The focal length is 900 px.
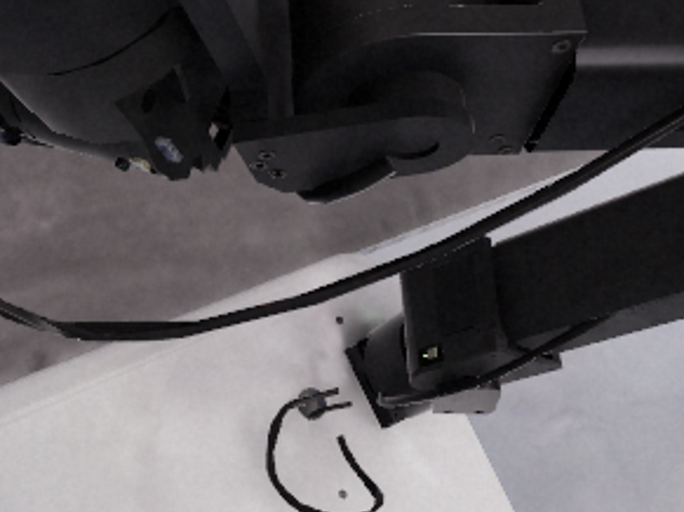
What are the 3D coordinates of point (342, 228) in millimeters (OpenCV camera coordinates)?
(0, -19, 611)

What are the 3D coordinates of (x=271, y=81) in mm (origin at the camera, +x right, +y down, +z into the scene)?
(-17, -43, 221)

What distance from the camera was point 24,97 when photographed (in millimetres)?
210

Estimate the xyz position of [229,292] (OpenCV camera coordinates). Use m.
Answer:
(-0.069, 0.022, 0.558)

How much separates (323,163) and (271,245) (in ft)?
1.178

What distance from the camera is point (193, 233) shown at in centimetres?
56.0

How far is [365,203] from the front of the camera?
62.7 centimetres

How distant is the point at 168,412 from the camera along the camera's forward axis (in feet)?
1.675

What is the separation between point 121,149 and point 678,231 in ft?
0.816

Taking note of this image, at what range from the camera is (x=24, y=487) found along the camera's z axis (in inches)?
18.32

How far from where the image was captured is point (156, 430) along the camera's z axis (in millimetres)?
504

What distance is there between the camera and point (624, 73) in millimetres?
213

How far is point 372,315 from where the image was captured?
592mm

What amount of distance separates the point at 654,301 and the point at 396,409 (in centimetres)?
20.6

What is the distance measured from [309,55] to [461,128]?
0.132ft

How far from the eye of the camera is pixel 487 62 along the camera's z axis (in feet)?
0.697
